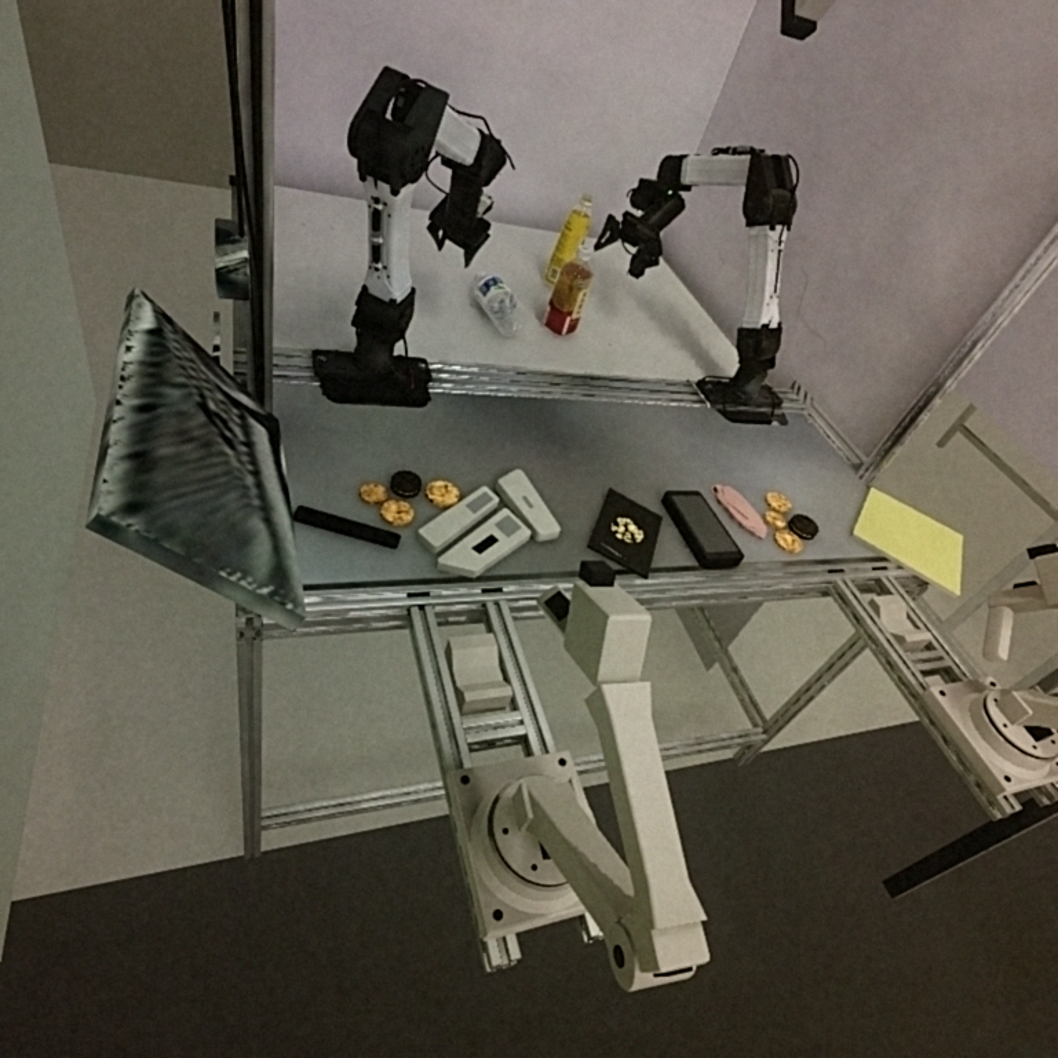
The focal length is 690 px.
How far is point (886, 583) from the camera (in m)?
1.181
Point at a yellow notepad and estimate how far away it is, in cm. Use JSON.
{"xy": [914, 547], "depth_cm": 125.6}
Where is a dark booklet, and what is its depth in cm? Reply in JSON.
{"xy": [630, 536], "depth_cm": 106.7}
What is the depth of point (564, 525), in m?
1.055
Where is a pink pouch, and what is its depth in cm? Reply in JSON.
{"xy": [750, 521], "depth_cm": 116.9}
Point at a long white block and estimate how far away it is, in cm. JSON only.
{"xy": [467, 517], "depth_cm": 98.7}
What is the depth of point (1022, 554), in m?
1.922
